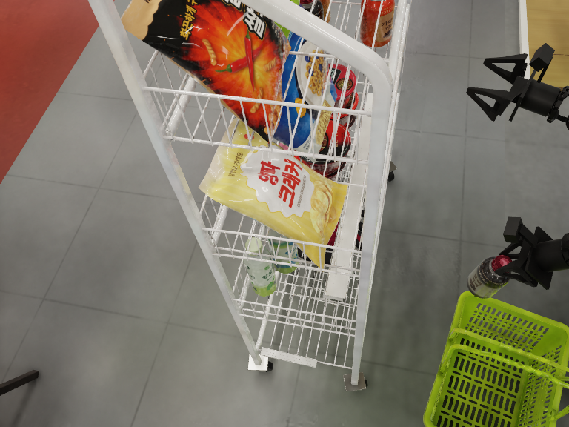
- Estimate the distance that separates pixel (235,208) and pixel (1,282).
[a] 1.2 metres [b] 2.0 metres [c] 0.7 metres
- a
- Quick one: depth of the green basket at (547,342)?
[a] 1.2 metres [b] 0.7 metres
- a
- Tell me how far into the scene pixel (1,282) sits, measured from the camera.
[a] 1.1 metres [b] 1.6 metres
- b
